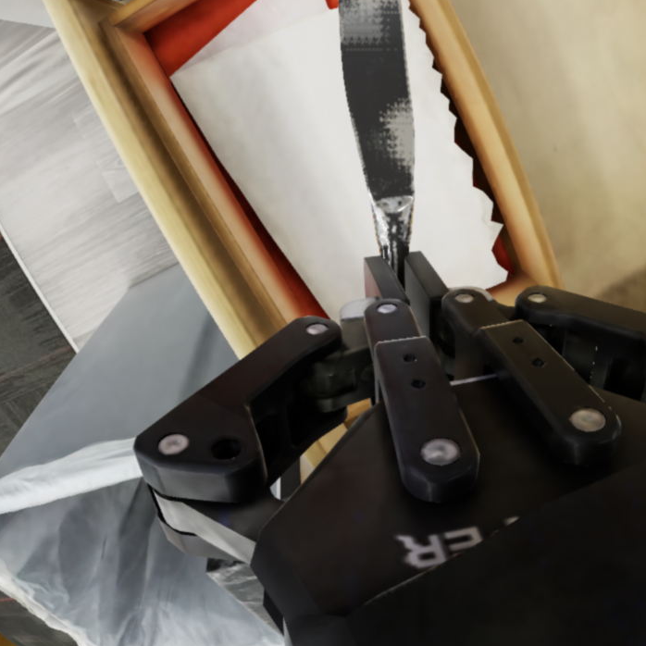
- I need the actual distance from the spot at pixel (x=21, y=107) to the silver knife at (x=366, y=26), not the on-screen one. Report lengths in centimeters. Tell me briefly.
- Around 105.0 centimeters, point to point.
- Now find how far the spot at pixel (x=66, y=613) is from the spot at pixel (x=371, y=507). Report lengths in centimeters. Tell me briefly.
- Roughly 69.7 centimeters.
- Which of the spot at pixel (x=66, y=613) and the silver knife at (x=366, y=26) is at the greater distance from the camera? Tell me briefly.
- The spot at pixel (x=66, y=613), I'd say.
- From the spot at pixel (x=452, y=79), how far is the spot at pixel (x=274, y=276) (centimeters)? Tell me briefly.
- That's roughly 15.1 centimeters.
